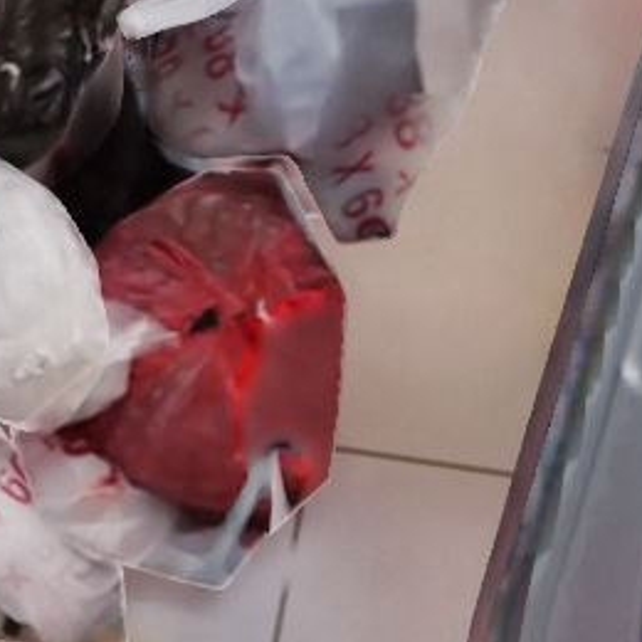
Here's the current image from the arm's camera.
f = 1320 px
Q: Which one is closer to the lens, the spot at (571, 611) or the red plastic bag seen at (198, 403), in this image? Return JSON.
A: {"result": "spot at (571, 611)"}
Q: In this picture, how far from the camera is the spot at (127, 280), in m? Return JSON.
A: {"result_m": 1.110}
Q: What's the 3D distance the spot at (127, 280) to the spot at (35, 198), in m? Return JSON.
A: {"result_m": 0.126}
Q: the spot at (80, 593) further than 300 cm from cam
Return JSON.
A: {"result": false}
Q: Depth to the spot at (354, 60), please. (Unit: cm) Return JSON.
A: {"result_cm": 101.9}
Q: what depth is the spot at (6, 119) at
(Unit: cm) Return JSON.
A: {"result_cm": 103.3}
